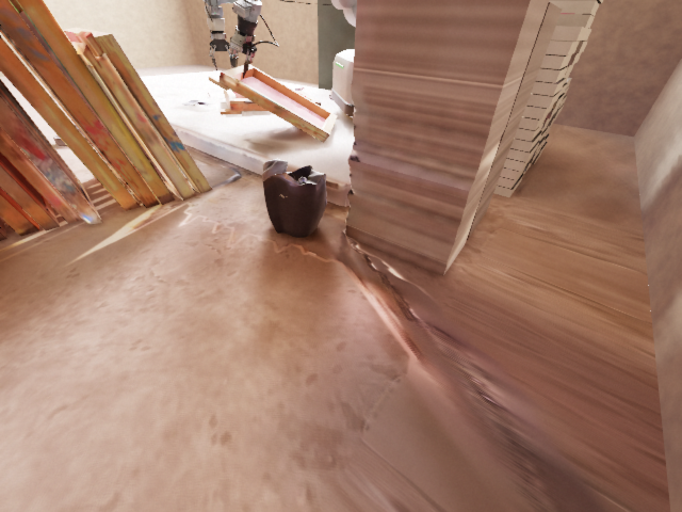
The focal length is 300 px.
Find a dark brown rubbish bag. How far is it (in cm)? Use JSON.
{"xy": [287, 195], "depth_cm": 67.6}
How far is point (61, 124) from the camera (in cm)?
66.4
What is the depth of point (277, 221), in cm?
74.7
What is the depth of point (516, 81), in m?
0.504
